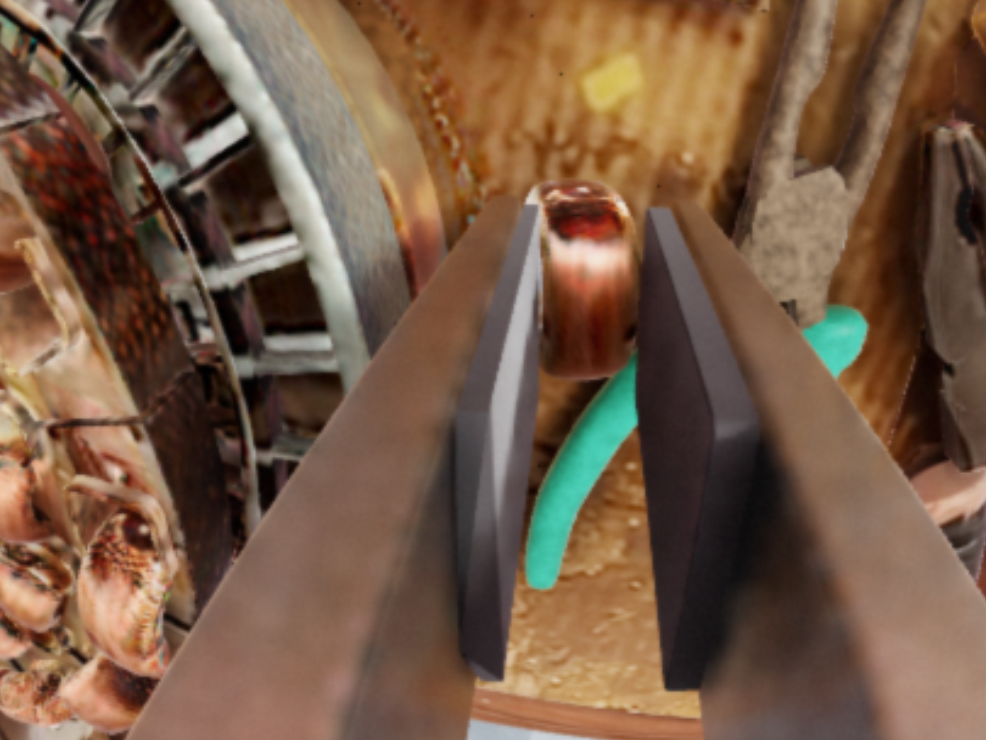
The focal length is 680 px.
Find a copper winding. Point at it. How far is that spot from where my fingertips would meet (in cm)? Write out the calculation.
Where the fingertips would meet: at (592, 304), depth: about 9.3 cm
Copper winding: at (573, 237), depth: about 8.7 cm
Forward = object depth - fingertip depth = 8.7 - 9.3 = -0.6 cm
Right of the fingertips: about -0.3 cm
Down from the fingertips: about -0.9 cm
Total distance = sqrt(forward^2 + right^2 + down^2) = sqrt((-0.6)^2 + (-0.3)^2 + (-0.9)^2) = 1.1 cm
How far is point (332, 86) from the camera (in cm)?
8.9
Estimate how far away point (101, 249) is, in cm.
6.5
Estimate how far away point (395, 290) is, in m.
0.096
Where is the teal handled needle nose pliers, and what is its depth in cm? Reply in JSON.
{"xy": [807, 220], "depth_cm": 11.1}
